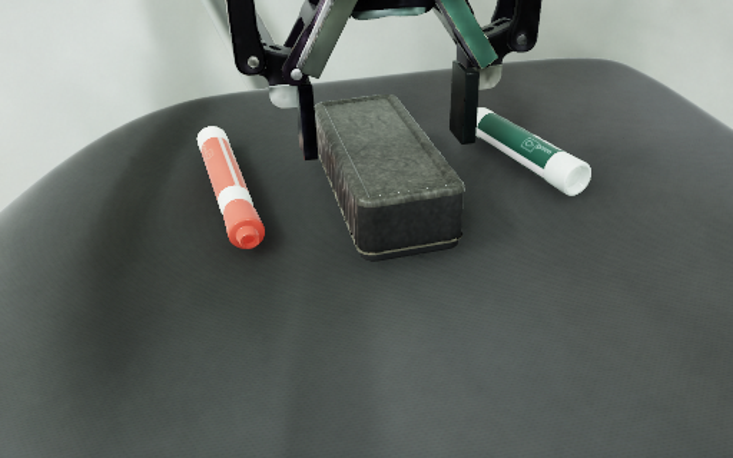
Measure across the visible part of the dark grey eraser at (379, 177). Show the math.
True span ≈ 5.7 cm
Opposite edges: (335, 195), (440, 153)
Span in pixels = √((440 − 335)² + (195 − 153)²) = 113 px
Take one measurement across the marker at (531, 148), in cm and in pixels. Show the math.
True span ≈ 1.8 cm
Opposite edges: (522, 165), (538, 137)
Span in pixels = √((538 − 522)² + (165 − 137)²) = 32 px
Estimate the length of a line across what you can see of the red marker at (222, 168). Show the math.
True span ≈ 1.6 cm
Opposite edges: (209, 173), (237, 163)
Span in pixels = √((237 − 209)² + (173 − 163)²) = 30 px
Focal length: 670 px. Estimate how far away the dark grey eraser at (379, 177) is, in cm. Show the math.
Distance from the camera = focal length × true span / span in pixels = 670 × 5.7 / 113 = 33.8 cm
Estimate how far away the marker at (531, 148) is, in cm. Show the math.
Distance from the camera = focal length × true span / span in pixels = 670 × 1.8 / 32 = 37.7 cm
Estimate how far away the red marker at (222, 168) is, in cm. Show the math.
Distance from the camera = focal length × true span / span in pixels = 670 × 1.6 / 30 = 35.7 cm
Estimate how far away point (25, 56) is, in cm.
61.8
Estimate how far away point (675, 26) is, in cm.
59.3
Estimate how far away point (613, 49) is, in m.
0.604
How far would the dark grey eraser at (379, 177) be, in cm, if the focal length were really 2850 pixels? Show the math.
Distance from the camera = focal length × true span / span in pixels = 2850 × 5.7 / 113 = 143.8 cm
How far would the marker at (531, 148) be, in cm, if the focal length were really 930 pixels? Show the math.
Distance from the camera = focal length × true span / span in pixels = 930 × 1.8 / 32 = 52.3 cm
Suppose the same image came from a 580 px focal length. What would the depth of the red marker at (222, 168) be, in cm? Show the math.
Distance from the camera = focal length × true span / span in pixels = 580 × 1.6 / 30 = 30.9 cm
